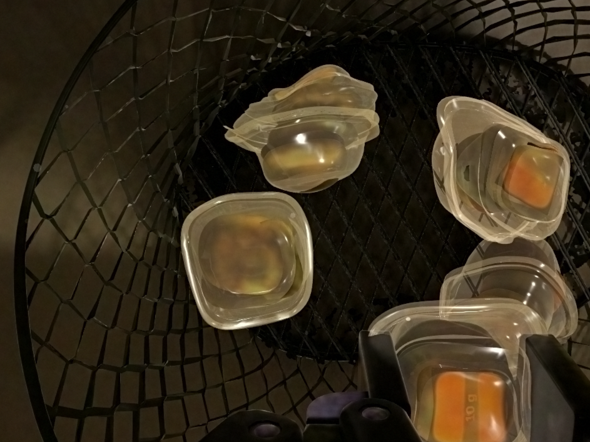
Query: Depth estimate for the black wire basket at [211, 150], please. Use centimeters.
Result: 24.0
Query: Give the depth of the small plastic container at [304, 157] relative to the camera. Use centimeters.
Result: 20.1
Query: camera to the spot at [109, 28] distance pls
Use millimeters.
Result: 130
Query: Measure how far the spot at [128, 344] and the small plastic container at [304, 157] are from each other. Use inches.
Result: 2.8
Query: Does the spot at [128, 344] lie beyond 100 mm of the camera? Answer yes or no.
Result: Yes.
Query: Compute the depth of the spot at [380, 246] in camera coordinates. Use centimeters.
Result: 25.2
